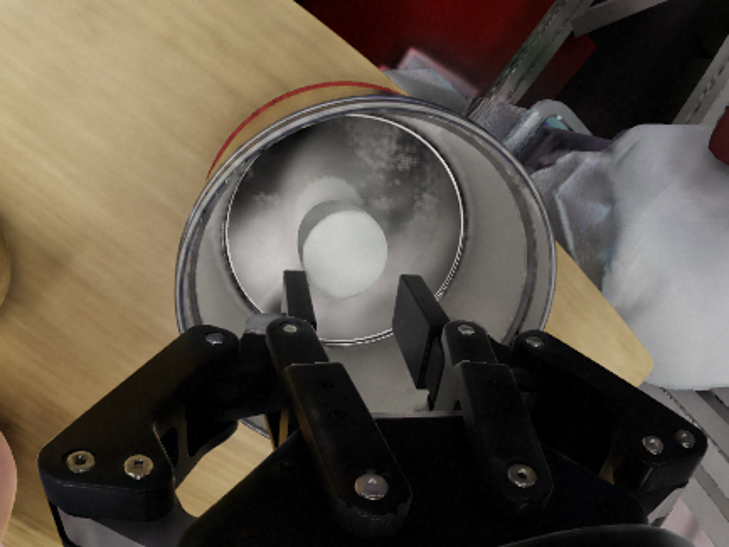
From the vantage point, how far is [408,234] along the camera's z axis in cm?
20.3

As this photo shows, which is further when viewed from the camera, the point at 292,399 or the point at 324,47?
the point at 324,47

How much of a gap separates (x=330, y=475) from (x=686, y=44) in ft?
4.364

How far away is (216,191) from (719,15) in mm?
1244

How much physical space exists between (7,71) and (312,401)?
19.4 cm

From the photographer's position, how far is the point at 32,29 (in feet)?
0.542

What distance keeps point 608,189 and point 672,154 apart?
0.222ft

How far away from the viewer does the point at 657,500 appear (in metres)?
0.090

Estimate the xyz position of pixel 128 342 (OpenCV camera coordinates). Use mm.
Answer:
(-113, 34, 230)

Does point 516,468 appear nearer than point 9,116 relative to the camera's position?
Yes

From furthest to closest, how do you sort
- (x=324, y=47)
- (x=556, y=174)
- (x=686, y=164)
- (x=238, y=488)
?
(x=556, y=174) → (x=686, y=164) → (x=324, y=47) → (x=238, y=488)

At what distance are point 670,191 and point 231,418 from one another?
15.36 inches

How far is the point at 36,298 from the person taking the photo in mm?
212

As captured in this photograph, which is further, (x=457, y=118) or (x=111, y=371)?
(x=111, y=371)

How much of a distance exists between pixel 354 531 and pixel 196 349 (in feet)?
0.188

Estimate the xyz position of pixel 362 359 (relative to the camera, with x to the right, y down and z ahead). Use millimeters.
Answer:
(0, 35, 210)

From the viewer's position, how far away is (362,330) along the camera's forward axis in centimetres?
21.7

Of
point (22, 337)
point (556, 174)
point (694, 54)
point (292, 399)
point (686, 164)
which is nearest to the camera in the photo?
point (292, 399)

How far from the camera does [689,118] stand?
1.631 ft

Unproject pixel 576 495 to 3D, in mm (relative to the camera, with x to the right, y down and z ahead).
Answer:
(40, 39, 83)

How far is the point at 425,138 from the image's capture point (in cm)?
18.8

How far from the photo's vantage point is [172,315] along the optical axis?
22.8cm

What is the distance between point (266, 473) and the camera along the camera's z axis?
0.265ft
